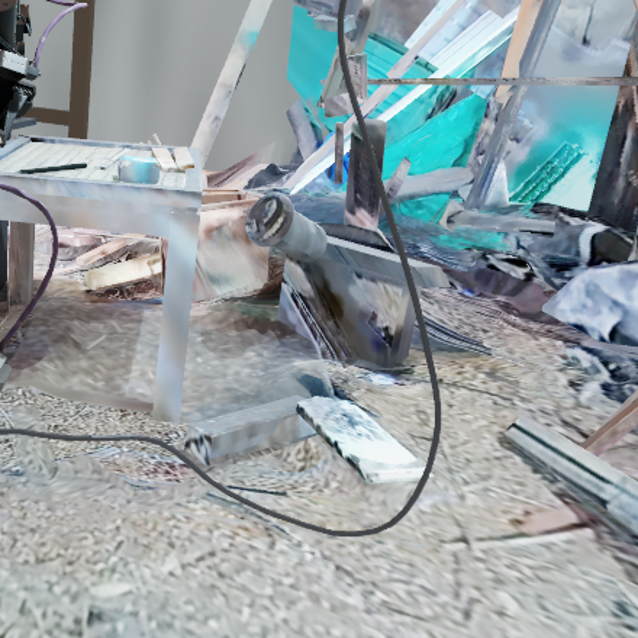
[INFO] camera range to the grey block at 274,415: 4 ft
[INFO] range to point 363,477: 3 ft
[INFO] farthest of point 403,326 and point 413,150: Point 413,150
